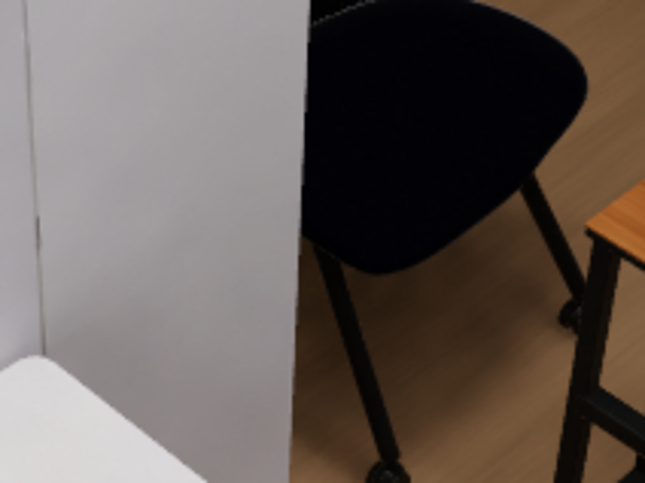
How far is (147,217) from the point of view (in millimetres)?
2641

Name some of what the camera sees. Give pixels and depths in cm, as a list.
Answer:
- office chair (397, 189): 318.8 cm

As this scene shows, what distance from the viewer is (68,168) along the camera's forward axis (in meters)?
2.493

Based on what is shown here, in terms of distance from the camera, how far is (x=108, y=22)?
2.417m

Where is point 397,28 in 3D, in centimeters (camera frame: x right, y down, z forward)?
(10.9, -31.2, 344.8)

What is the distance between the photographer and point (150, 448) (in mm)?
2504

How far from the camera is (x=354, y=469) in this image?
3445 mm

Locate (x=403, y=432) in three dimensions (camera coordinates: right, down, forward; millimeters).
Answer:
(121, 288, 3503)

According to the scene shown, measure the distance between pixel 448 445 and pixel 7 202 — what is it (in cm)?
121.4

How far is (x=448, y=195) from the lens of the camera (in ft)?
10.442

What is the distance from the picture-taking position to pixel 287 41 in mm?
2659

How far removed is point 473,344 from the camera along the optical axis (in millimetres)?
3645
